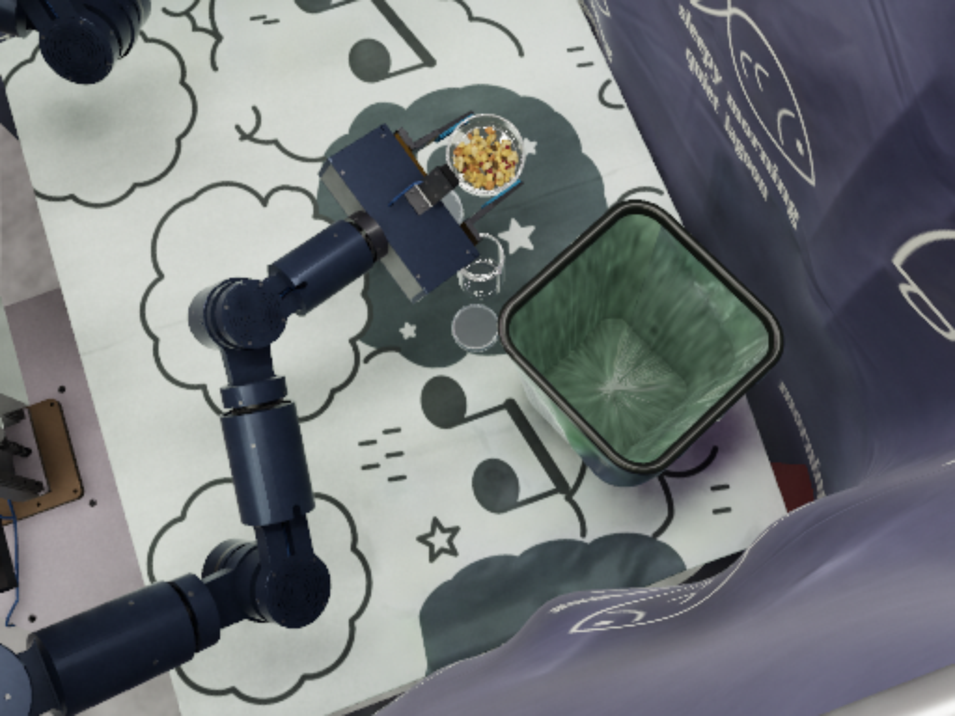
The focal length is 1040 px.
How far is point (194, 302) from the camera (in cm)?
100.1
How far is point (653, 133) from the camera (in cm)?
137.5
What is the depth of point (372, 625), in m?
1.253
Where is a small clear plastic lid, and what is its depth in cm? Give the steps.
Position in the image: (476, 330)
Edge pixels: (474, 304), (474, 352)
Span in the image = 352 − 304 = 48 px
True span ≈ 6.3 cm
Distance from the camera = focal length × true span ÷ span in the image = 1040 × 6.3 ÷ 48 = 136.5 cm
